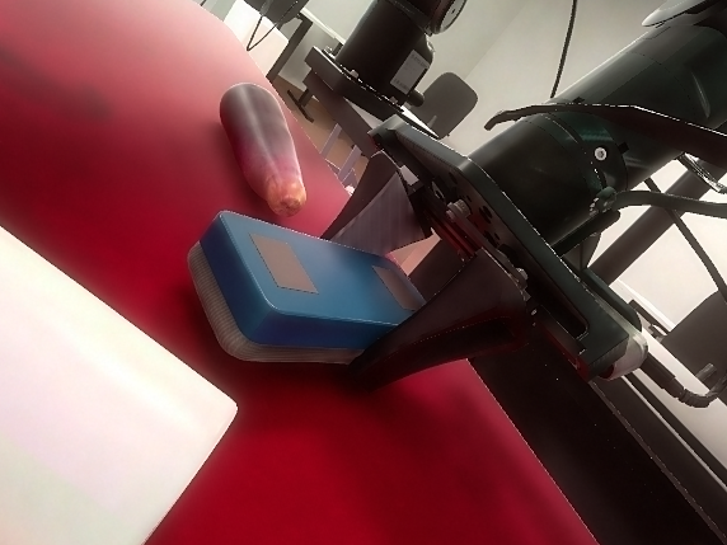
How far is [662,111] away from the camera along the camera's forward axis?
0.687ft

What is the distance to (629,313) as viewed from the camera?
0.260 metres

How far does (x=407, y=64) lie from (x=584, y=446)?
442 mm

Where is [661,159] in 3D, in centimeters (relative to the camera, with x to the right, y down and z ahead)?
(13.2, -5.0, 22.1)

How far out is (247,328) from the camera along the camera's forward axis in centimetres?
16.7

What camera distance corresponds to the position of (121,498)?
0.079 metres

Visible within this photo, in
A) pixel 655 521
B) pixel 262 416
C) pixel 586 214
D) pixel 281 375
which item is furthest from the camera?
pixel 655 521

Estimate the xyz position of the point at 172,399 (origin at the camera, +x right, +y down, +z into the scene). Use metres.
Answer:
(-0.033, 0.022, 0.091)

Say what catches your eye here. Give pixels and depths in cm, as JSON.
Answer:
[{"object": "purple eggplant", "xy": [263, 130], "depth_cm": 31.9}]

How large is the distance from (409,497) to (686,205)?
15.7cm

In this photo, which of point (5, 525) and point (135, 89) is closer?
point (5, 525)

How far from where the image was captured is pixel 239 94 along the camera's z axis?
1.137ft

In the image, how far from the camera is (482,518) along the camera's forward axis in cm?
21.5

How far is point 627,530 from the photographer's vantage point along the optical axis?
451 mm

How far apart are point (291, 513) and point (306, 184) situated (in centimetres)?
29.0

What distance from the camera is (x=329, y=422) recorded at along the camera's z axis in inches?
7.80

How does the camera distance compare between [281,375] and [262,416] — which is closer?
[262,416]

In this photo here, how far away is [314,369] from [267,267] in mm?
58
